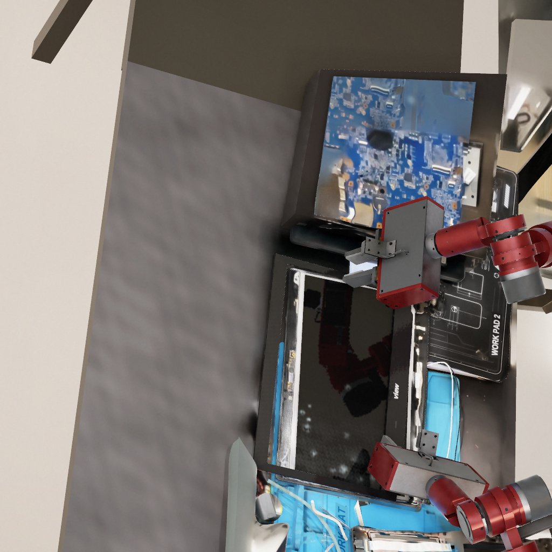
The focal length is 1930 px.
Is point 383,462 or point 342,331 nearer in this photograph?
point 383,462

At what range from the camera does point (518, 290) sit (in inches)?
106.98

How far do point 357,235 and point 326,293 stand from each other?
4.12 inches

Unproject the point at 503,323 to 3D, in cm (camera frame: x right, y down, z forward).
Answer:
(35.8, 7.4, 303.9)

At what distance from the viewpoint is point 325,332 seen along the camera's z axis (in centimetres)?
289.5

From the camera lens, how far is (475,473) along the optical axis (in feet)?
9.02

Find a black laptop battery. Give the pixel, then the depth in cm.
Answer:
(307,235), 292.3 cm

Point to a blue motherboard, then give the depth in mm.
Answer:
(422,122), 3039 mm

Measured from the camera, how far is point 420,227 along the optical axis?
282.7 centimetres

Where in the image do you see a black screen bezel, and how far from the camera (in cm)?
(269,366), 283.2 cm

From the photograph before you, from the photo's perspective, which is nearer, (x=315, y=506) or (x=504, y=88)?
(x=315, y=506)

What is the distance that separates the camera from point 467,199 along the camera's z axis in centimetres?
302.7

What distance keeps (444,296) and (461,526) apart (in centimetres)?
52.5

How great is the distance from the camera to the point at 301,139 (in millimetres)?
2985

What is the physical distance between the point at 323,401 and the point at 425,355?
0.657ft

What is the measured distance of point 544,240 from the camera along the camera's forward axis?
2.77m

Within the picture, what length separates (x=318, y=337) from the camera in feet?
9.47

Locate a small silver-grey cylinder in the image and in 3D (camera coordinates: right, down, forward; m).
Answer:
(263, 508), at (-0.017, 0.330, 2.737)

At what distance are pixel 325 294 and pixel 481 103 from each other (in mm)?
444

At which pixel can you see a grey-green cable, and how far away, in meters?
(322, 519), 2.767 meters

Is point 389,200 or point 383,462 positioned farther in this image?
point 389,200

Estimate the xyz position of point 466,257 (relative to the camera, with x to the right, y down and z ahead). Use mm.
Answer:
(295, -28, 2999)
